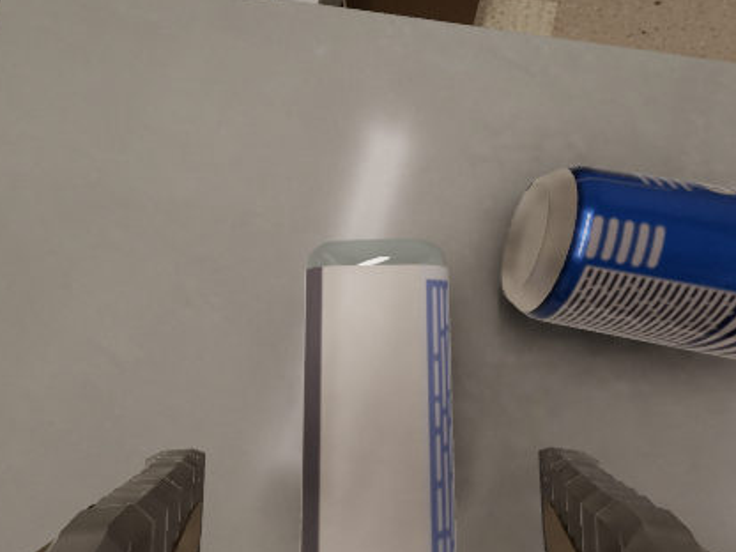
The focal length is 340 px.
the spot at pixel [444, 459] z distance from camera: 0.12 m
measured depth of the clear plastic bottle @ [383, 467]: 0.11 m
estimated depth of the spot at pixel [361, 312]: 0.12 m
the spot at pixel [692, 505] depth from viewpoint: 0.15 m
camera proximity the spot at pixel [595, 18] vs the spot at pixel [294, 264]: The spot at pixel [294, 264]
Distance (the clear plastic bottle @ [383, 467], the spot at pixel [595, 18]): 1.57 m
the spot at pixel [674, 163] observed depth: 0.18 m
